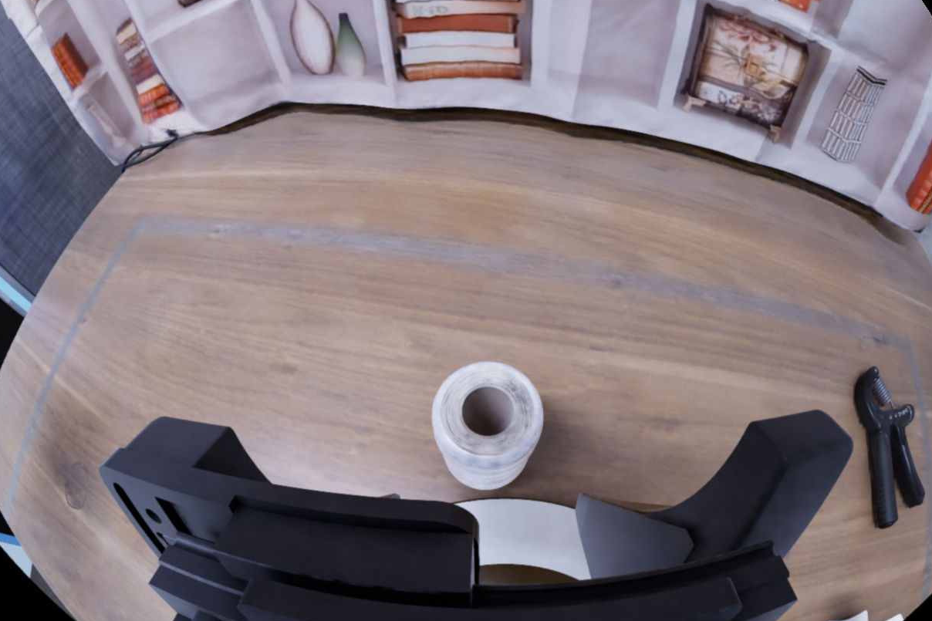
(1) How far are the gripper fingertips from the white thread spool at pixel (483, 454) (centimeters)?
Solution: 2.2 cm.
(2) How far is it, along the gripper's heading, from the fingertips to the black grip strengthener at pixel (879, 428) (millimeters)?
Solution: 56 mm.
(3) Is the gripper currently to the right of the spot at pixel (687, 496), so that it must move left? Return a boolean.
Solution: False
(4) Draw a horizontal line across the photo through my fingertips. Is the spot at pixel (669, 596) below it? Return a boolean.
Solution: True.
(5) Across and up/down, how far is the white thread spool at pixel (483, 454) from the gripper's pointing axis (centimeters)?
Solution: Left 0.3 cm, up 1.9 cm.
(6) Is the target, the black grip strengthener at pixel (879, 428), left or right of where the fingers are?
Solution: Right.
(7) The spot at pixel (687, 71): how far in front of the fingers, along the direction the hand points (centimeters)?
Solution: 29.5 cm.
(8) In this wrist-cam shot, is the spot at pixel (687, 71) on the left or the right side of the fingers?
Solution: Right.
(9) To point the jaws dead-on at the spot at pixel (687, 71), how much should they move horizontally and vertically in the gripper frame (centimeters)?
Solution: Right 21.6 cm, up 25.6 cm.
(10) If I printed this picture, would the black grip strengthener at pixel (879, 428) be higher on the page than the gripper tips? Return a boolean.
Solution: True.
